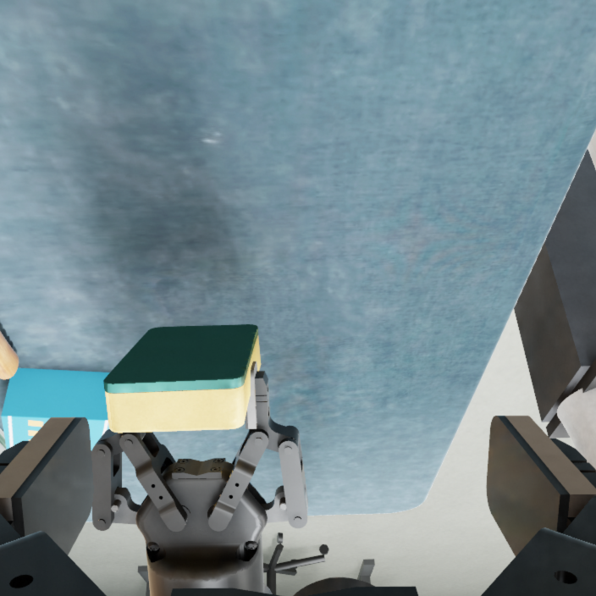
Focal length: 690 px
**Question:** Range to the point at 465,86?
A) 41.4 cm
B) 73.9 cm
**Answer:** A)

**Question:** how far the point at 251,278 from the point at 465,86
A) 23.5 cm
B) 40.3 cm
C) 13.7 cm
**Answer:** A)

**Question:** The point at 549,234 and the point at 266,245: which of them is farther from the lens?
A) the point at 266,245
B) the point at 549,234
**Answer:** B)

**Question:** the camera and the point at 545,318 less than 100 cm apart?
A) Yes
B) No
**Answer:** A)

